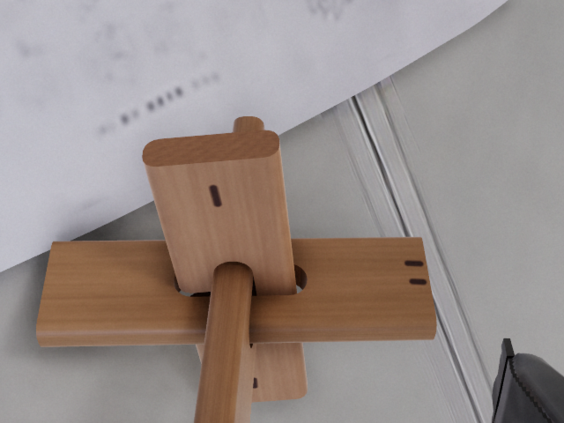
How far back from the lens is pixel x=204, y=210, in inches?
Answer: About 6.5 in
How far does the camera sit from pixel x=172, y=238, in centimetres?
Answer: About 17.2 cm
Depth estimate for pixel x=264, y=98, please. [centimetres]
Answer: About 23.1 cm
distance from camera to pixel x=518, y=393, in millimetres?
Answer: About 86 mm
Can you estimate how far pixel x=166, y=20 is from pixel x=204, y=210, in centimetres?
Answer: About 7.1 cm
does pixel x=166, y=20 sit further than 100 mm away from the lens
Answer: Yes
